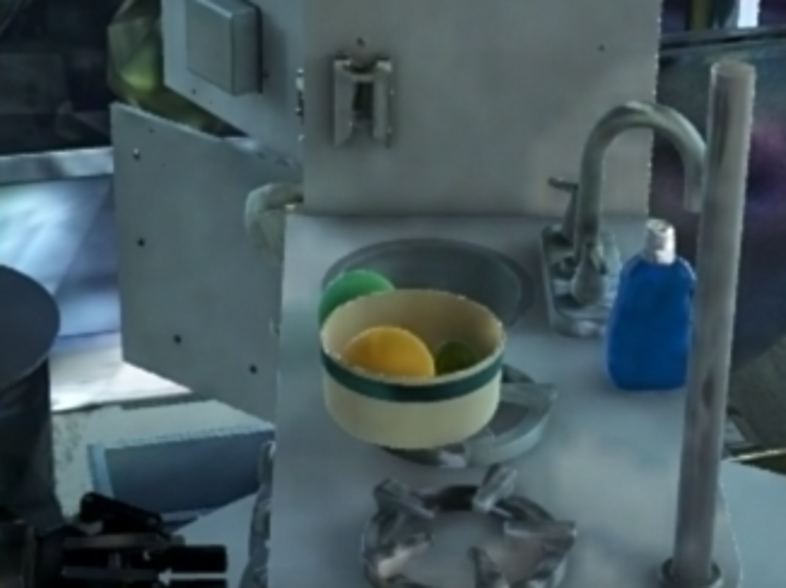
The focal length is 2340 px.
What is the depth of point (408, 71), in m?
1.861
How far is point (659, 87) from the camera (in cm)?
285.6
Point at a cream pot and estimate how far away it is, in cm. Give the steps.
Pixel: (403, 401)
Edge pixels: (323, 368), (501, 368)
Span in the image = 501 - 323 = 178 px
Real span ≈ 11.8 cm
Depth = focal length * real span / span in the image = 2340 * 11.8 / 178 = 155.1 cm
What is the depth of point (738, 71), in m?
1.329
